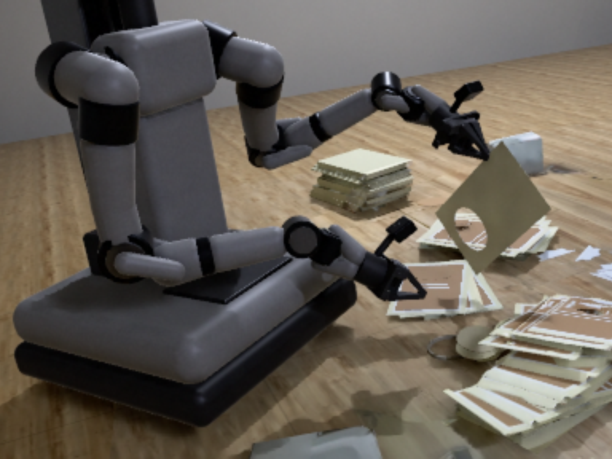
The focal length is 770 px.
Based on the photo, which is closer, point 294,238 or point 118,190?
point 118,190

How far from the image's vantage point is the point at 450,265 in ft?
5.814

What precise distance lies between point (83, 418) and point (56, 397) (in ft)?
0.378

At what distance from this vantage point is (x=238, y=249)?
126.0cm

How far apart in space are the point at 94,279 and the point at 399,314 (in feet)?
1.991

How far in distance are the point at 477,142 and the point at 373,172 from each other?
2.368ft

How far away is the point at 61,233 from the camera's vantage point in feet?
8.094

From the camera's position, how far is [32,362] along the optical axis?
1445 mm

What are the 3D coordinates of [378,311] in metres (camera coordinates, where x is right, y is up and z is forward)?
(0.153, -0.173, 1.632)

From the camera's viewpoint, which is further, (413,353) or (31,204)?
(31,204)

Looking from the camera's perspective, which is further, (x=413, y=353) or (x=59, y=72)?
(x=413, y=353)

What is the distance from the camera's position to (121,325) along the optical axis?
129.4cm

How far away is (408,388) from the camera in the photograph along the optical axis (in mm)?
1338

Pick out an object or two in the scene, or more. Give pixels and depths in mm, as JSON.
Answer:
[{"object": "cream rectangular board", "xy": [376, 168], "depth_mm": 2233}]

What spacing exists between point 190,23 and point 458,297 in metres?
0.769

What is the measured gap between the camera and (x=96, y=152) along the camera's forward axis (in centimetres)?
114.3

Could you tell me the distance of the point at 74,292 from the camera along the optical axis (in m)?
1.455

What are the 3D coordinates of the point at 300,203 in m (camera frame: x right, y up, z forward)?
(-0.017, 0.082, 2.415)
